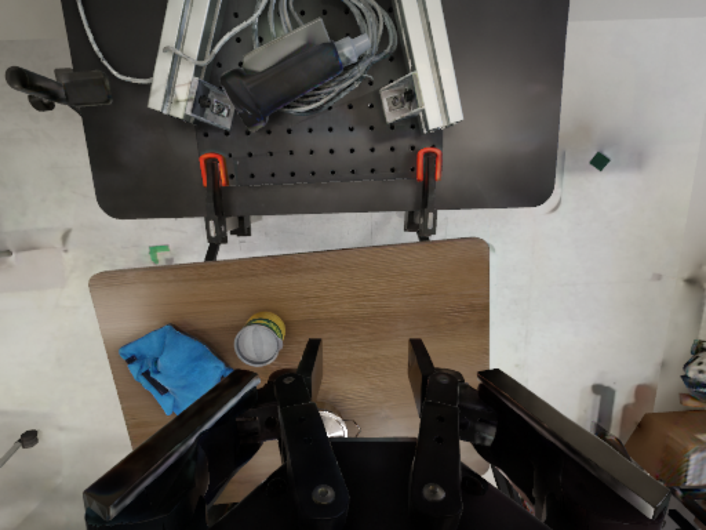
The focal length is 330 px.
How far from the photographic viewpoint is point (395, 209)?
43.8cm

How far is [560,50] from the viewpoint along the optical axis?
403 mm

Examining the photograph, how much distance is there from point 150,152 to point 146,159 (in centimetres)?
1.0

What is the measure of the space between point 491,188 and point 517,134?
7.2cm

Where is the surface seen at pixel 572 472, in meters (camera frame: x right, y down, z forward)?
(0.057, 0.054, 0.086)

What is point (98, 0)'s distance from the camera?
1.243ft

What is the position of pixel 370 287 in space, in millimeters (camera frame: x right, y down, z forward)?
(27, 36, 530)

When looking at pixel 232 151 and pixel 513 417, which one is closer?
pixel 513 417

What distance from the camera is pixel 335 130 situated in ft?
1.325

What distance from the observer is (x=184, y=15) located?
34.8 cm

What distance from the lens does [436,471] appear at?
0.082 metres

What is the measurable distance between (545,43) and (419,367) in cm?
45.2

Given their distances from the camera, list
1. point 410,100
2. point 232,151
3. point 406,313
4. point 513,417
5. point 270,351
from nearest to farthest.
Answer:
point 513,417, point 410,100, point 232,151, point 270,351, point 406,313

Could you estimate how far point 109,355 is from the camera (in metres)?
0.539

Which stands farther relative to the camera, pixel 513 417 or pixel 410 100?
pixel 410 100

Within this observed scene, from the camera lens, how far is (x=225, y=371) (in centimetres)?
53.8

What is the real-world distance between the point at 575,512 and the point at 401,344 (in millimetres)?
481
